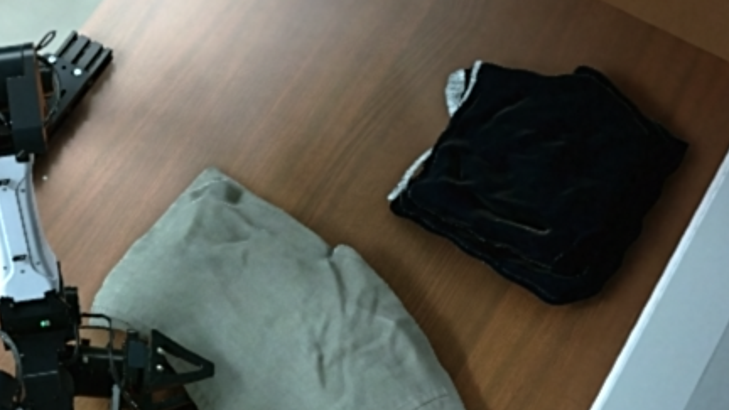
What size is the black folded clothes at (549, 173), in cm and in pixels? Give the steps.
True size ≈ 26.5 cm
Endpoints: (450, 115), (642, 228)
Size in pixels = sqrt((642 - 450)^2 + (228 - 115)^2) = 223 px
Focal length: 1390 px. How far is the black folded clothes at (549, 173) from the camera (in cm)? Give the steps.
Depth = focal length * true size / size in pixels = 1390 * 26.5 / 223 = 165.2 cm
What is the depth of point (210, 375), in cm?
152.1
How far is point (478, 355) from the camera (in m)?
1.618
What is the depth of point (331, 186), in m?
1.718
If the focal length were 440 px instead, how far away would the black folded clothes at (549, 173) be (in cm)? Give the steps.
Depth = focal length * true size / size in pixels = 440 * 26.5 / 223 = 52.3 cm
